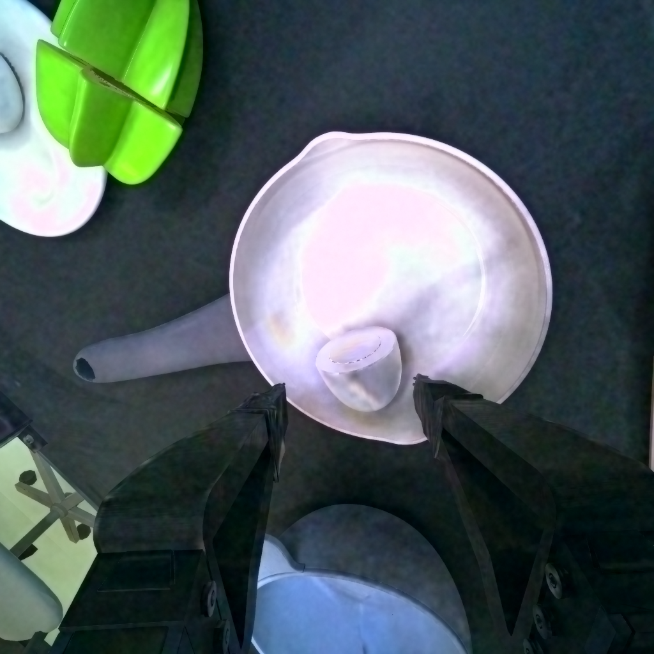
From the lens, point [18, 0] is about 150 millimetres away.
Point [155, 48] appears at a camera distance of 126 millimetres.
Point [102, 242] is positioned to the gripper's left.
Pointing the TCP at point [155, 48] means moving it in the image up.
The end-effector-frame vertical offset from the gripper line to point [102, 242] comes out to 34 millimetres up.
Relative to my fingers, point [18, 0] is on my left.
